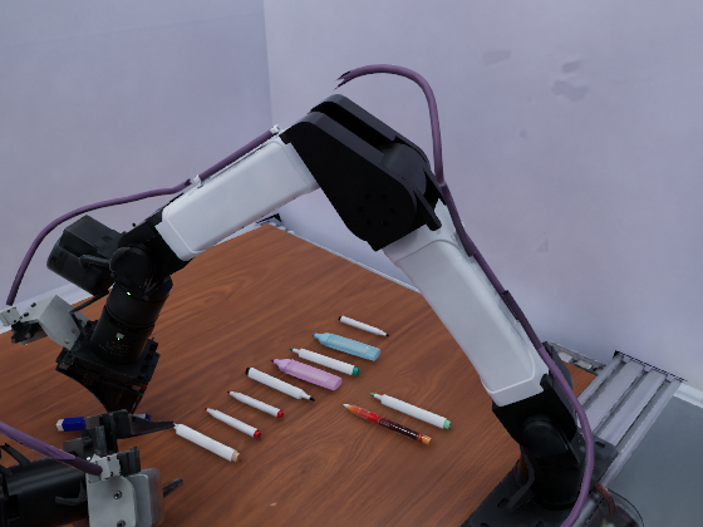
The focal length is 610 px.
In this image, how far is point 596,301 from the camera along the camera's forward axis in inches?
34.13

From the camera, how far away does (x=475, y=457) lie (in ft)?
2.324

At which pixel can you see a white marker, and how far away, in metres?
(197, 436), 0.725 metres

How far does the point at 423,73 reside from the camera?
0.931 metres

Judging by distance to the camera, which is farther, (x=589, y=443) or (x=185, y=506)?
(x=185, y=506)

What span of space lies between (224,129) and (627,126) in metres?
0.716

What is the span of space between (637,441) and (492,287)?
33.3 cm

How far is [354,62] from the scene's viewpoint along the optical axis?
40.14 inches

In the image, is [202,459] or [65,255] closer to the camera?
[65,255]

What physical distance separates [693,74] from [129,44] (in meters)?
0.807

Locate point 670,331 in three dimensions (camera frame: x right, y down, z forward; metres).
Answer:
(0.426, 0.091, 0.806)

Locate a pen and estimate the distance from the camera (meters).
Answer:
(394, 428), 0.739 meters

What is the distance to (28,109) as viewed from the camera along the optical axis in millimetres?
897

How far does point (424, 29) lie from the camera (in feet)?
2.954

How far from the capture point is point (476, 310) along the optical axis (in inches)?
21.17

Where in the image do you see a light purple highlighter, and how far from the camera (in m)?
(327, 379), 0.808 m

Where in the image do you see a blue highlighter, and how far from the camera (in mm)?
(338, 343), 878 mm

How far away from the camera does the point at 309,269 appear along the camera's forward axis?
1091mm

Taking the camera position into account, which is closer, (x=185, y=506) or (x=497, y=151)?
(x=185, y=506)

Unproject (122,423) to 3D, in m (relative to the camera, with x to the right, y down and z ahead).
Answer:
(-0.187, 0.131, 0.498)

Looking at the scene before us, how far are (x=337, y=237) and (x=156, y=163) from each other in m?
0.370
